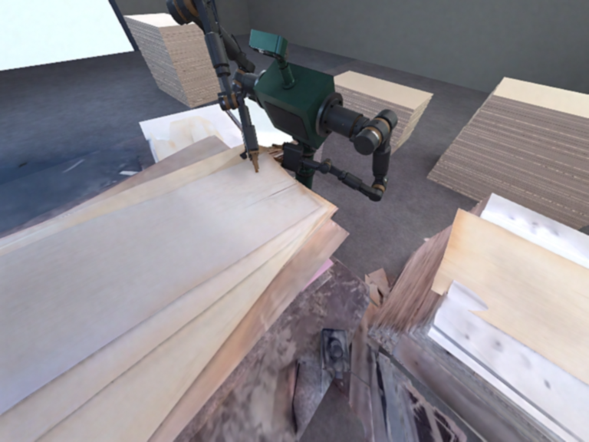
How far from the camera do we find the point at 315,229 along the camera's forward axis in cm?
69.2

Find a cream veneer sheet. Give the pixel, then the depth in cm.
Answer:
(154, 391), 40.7 cm

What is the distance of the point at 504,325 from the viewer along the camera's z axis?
585 mm

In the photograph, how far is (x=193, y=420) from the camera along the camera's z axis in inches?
17.13

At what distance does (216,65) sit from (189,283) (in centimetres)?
78.4

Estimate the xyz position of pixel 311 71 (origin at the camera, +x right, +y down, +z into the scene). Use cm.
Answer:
(6.9, -59.8, 70.8)

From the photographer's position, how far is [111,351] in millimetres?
439

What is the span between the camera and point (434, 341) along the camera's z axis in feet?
1.945

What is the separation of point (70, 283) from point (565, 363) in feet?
4.811

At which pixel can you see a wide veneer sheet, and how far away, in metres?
(121, 351), 0.439 metres

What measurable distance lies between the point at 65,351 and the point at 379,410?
1409mm

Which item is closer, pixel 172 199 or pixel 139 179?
pixel 172 199

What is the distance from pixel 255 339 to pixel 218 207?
1.543 feet

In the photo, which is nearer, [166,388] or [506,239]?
[166,388]

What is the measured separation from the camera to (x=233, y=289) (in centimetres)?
54.6

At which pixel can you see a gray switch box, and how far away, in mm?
[337, 341], 489 mm

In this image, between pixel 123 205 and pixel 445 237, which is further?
pixel 445 237

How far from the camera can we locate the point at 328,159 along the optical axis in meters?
0.929

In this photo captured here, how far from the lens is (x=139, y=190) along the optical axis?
72.4 centimetres

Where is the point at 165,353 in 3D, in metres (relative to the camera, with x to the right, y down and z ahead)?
(-0.327, 0.335, 0.447)
